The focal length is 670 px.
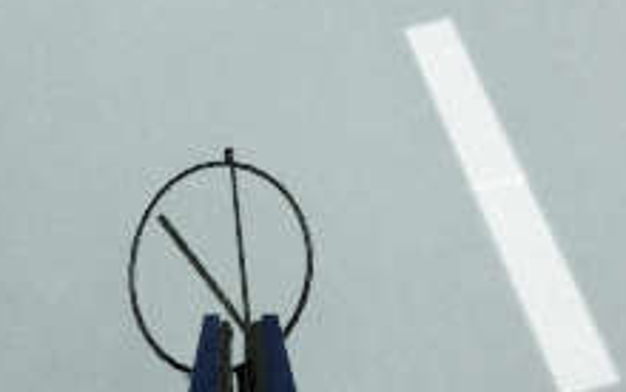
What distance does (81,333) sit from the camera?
26.5cm

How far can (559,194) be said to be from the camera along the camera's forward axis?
294 mm

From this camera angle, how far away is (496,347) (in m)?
0.273

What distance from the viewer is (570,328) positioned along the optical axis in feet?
0.908

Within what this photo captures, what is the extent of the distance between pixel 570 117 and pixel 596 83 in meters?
0.022

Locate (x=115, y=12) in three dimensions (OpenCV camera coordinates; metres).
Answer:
(-0.097, -0.090, 0.313)

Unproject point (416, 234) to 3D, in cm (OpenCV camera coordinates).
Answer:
(4.1, 1.4, 28.5)

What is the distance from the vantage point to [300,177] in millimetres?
290

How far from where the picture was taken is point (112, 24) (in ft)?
1.018

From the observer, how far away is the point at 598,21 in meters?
0.323

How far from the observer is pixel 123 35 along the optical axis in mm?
309

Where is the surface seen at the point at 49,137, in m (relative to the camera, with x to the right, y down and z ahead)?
(-0.118, -0.026, 0.290)

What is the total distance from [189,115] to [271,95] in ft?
0.126

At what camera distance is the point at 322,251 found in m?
0.281
